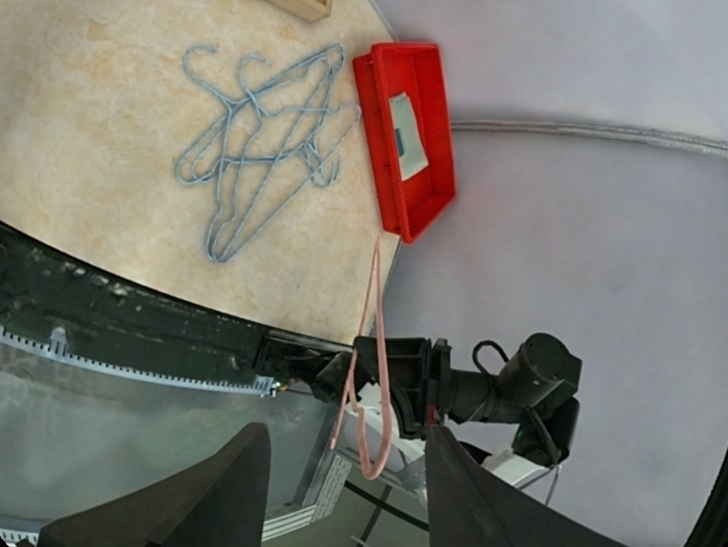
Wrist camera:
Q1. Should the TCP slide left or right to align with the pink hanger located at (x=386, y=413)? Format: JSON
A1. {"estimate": "right"}

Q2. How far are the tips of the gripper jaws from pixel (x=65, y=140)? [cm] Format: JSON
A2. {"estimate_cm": 41.0}

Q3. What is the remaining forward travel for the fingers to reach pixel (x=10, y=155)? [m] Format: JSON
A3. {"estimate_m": 0.082}

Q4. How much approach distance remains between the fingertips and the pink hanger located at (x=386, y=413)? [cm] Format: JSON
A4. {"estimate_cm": 3.7}

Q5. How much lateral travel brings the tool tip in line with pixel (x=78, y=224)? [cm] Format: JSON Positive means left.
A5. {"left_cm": 32.8}

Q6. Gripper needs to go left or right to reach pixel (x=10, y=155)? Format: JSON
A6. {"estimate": "left"}

